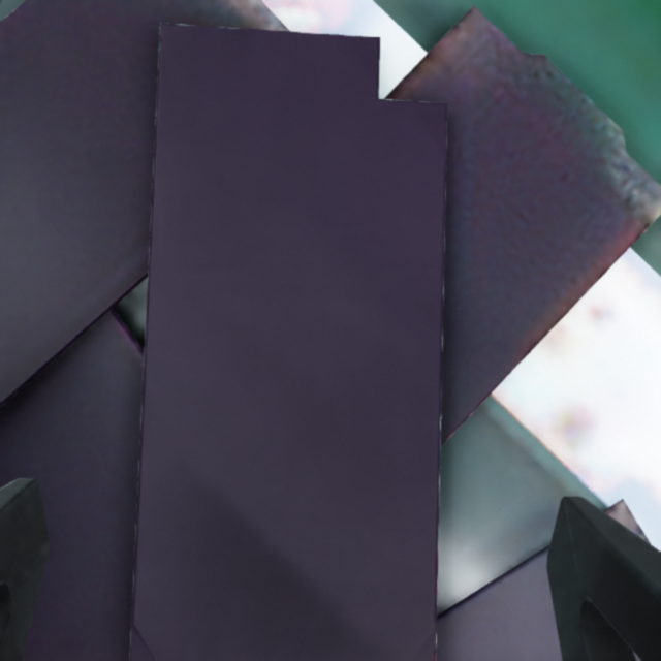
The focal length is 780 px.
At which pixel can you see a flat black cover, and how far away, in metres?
[329, 168], 0.170 metres

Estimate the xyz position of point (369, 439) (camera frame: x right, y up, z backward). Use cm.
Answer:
(0.8, -2.3, -16.6)

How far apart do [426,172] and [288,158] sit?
0.030m

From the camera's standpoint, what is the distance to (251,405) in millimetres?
165

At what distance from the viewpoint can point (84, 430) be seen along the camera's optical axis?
0.552 feet

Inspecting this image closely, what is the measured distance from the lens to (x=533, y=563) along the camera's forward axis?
176 mm

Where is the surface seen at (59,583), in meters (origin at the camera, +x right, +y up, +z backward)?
(-0.058, -0.054, -0.167)

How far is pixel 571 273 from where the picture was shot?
0.176 metres

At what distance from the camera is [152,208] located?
166mm

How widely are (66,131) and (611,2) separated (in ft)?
0.428

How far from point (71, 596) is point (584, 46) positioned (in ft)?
0.561

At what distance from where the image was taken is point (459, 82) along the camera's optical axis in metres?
0.176

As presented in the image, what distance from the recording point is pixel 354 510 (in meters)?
0.165

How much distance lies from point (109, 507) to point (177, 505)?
0.016m

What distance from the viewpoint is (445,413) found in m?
0.176
